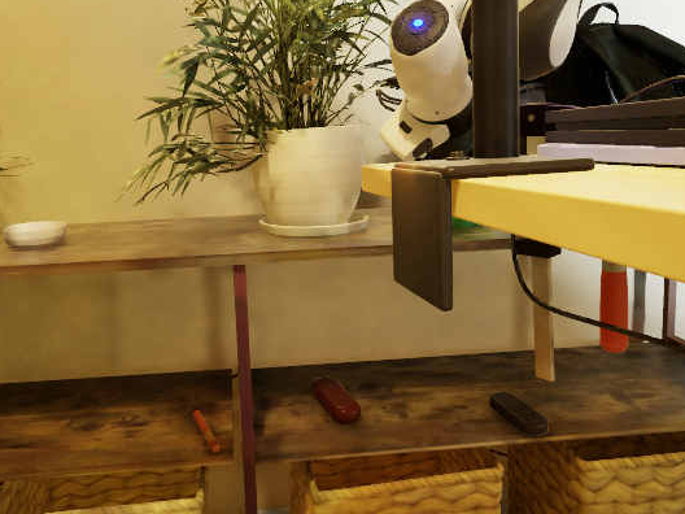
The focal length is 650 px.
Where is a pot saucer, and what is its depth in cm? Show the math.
Position in the image: (354, 220)
Opposite edges: (262, 229), (367, 224)
Apparent size = √((367 − 262)² + (229 − 224)²) = 105 px
Actual size ≈ 16.1 cm
Depth = focal length × actual size ÷ apparent size = 650 × 16.1 ÷ 105 = 99.7 cm
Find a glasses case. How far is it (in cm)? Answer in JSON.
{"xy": [328, 390], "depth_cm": 108.8}
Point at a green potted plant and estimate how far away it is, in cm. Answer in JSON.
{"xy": [295, 179], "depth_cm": 94.1}
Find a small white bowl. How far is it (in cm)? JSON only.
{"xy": [49, 234], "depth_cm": 96.2}
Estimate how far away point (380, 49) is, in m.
1.24
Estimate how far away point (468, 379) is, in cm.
118.0
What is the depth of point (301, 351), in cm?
129.9
